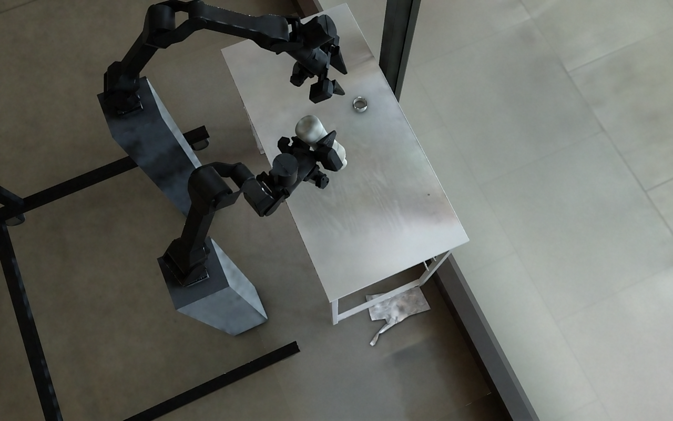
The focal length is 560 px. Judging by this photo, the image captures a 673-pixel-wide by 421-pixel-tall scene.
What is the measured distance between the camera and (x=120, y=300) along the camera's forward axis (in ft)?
7.047

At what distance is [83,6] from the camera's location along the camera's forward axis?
8.337ft

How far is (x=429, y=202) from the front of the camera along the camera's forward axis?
4.875 feet

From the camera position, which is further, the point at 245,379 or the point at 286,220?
the point at 286,220

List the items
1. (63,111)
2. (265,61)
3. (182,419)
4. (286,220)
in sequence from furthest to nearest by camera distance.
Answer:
(63,111) > (286,220) > (182,419) > (265,61)

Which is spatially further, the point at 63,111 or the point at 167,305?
the point at 63,111

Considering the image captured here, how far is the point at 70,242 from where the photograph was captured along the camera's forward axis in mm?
2215

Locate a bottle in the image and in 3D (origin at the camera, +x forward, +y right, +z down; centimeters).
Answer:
(308, 126), at (133.1, -6.6, -20.0)

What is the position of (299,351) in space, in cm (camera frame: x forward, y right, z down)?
(196.2, -13.0, 49.5)

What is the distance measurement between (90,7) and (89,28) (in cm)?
11.5

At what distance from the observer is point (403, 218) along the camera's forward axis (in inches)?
57.98

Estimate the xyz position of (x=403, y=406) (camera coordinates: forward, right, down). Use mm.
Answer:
(2032, 242, 711)

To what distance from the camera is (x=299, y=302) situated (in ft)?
7.030

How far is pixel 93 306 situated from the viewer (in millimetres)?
2142

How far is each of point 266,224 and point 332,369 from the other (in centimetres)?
61.8

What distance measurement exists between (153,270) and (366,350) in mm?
883

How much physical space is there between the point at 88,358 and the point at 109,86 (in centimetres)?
117.9

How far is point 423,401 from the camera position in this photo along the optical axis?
203.6 cm
